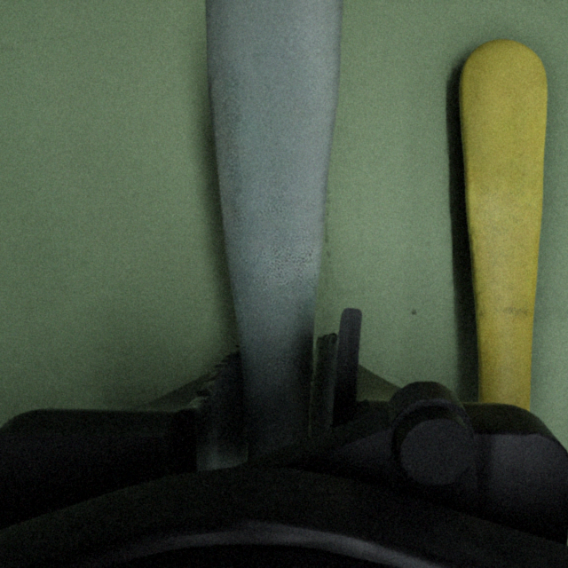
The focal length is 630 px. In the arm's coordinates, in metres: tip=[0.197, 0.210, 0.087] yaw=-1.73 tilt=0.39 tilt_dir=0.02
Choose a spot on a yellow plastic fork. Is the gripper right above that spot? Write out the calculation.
Yellow plastic fork: pixel (499, 108)
Spot straight below the gripper: (292, 379)
Error right in the picture ≈ 0.055 m
Error up in the picture ≈ 0.070 m
Picture right, in the arm's axes = (cos(yaw), sin(yaw)) = (cos(-1.73), sin(-1.73)) = (-0.159, -0.987)
Picture up, in the arm's axes = (-sin(yaw), cos(yaw)) = (0.987, -0.159)
Move = error right · picture right + error up · picture up = 0.055 · (-0.159, -0.987) + 0.070 · (0.987, -0.159) = (0.060, -0.065) m
Goal = tip + move = (0.197, 0.210) + (0.060, -0.065) = (0.257, 0.145) m
Distance to move = √(0.060² + (-0.065)²) = 0.088 m
Lined up (within 0.02 m)? 0.088 ≥ 0.02, so no
